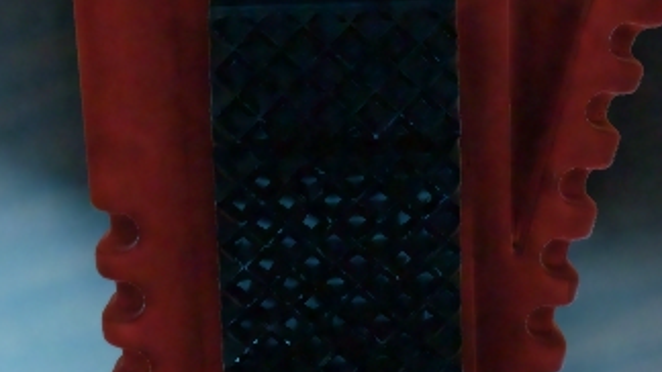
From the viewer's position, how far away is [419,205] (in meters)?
0.08

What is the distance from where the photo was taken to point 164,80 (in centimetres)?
8.1

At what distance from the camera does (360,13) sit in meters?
0.08

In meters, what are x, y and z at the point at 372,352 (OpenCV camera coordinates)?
(0.002, 0.009, 0.080)

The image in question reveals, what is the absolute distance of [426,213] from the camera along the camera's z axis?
0.08 metres

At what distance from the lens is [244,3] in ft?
0.25

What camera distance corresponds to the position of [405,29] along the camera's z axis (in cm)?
7.6

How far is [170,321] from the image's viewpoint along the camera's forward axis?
3.28 inches

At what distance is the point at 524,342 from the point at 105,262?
2.4 centimetres

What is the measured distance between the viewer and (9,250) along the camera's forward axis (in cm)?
13.2

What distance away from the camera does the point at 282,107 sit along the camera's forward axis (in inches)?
3.01

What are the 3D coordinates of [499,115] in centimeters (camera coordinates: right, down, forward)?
(0.9, -0.4, 8.1)

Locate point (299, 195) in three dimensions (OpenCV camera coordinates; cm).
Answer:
(-0.2, 0.0, 7.7)

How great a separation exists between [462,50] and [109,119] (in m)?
0.02
